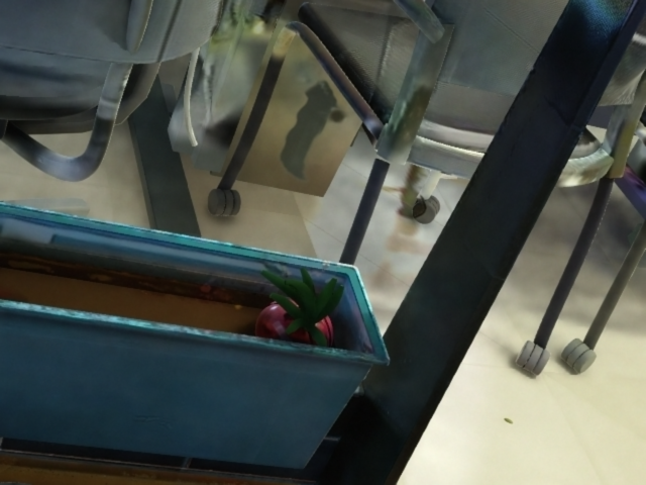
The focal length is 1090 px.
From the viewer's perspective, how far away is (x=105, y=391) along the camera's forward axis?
67.1 centimetres

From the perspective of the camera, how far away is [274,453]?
73.9 cm

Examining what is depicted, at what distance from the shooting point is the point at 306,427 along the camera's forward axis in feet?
2.381

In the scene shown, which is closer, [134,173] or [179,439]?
[179,439]

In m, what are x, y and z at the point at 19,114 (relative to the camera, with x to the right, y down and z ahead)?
(-0.363, -0.153, 1.299)

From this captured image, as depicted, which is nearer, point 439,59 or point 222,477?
point 222,477

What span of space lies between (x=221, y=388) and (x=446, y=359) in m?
0.143

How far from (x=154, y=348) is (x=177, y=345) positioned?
1.3 centimetres

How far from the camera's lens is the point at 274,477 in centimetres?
80.5

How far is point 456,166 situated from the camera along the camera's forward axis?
1662 mm

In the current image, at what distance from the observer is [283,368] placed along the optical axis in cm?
68.1

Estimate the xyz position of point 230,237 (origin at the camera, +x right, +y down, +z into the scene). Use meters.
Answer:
(-0.176, -0.009, 2.069)

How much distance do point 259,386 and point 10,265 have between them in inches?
6.93

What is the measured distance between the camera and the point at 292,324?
2.223 feet

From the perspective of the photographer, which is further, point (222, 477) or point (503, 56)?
point (503, 56)

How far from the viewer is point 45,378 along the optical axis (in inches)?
25.78

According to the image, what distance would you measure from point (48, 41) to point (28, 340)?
641 millimetres

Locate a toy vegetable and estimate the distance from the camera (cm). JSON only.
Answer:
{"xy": [296, 325], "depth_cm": 68.1}
